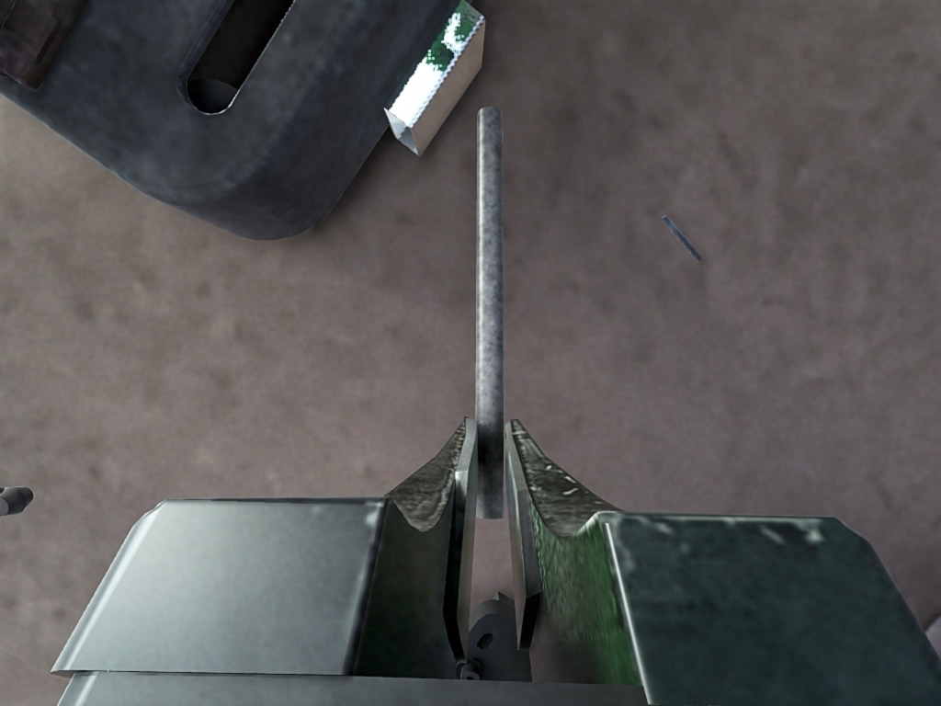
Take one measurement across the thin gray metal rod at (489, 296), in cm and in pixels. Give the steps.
Real span ≈ 15.1 cm
Endpoints: (489, 106), (489, 519)
Apparent span = 519 - 106 = 413 px
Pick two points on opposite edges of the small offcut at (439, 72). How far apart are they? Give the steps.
Real span ≈ 6.2 cm
Endpoints: (396, 138), (480, 12)
Apparent span = sqrt((480 - 396)^2 + (138 - 12)^2) = 151 px
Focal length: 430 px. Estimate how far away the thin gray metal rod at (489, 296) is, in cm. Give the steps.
Depth = focal length * real span / apparent span = 430 * 15.1 / 413 = 15.7 cm
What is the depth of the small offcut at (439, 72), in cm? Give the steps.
Depth = focal length * real span / apparent span = 430 * 6.2 / 151 = 17.7 cm
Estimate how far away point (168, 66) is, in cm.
13.4
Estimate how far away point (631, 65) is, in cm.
20.4
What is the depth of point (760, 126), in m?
0.21
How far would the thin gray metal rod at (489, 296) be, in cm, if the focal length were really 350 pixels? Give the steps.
Depth = focal length * real span / apparent span = 350 * 15.1 / 413 = 12.8 cm
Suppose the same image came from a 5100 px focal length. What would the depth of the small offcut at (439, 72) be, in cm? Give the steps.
Depth = focal length * real span / apparent span = 5100 * 6.2 / 151 = 209.4 cm
